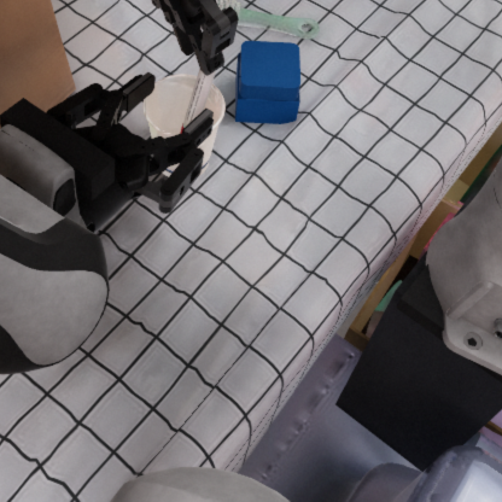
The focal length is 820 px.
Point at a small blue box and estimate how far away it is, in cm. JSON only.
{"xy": [274, 99], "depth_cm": 81.8}
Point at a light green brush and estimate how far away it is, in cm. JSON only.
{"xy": [296, 27], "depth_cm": 91.9}
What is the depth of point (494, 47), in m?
0.92
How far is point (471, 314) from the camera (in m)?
0.70
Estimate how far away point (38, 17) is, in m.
0.76
